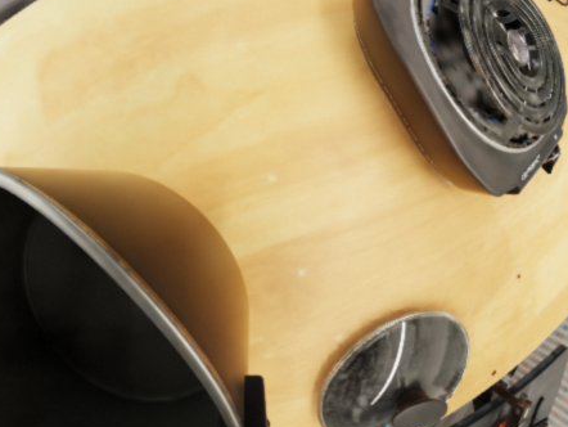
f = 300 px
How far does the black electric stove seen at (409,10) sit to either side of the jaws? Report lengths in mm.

right: 109

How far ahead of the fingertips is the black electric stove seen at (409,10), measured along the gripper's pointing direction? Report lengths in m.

0.077

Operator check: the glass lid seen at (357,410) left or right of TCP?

right

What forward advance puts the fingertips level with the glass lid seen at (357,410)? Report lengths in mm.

110

